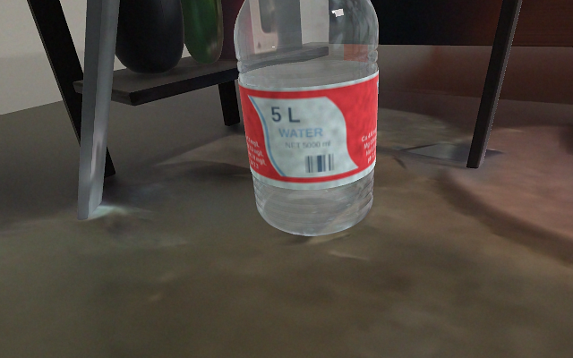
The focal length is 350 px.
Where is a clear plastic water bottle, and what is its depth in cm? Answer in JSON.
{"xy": [319, 65], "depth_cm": 34.5}
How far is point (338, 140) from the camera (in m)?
0.38
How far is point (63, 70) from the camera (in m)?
0.57
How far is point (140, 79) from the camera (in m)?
0.55
